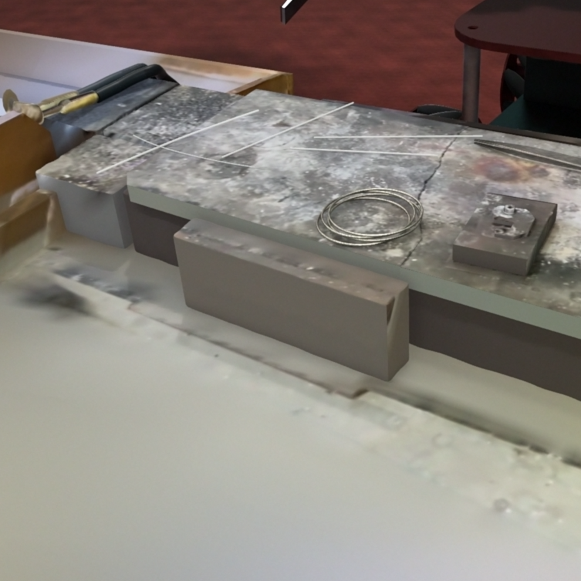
So how far away from us is the black hose seen at [125, 83] in this picture (cm)? A rough figure will do. Tell me briefly.

About 84 cm from the camera.

Is it the case that the brass torch seen at [89, 98] lies farther from the camera than the brick seen at [287, 279]? Write 1 for yes and 0 for no.

1

What's the camera depth reading for the point at [466, 260] (cm)? A rough figure will do. Tell me briefly.

Roughly 52 cm.

What's the distance from my viewpoint to the point at [441, 144] (cm)? A rough figure will do. Tell me briefly.

The camera is 66 cm from the point at [441, 144].

farther from camera: the point at [496, 265] than the point at [478, 135]? Write 1 for yes and 0 for no.

0

depth of the brown block seen at [523, 223]
(Unit: cm) A rough figure will do. Tell me briefly.

It's about 53 cm away.

Compare the point at [81, 64] with the point at [245, 237]: which one is closer to the camera? Tell me briefly.

The point at [245, 237] is nearer.

Tell me the distance from the viewpoint to the point at [219, 206]. (Unit: cm) A rough figure will do. Tell me briefly.

Estimated at 61 cm.

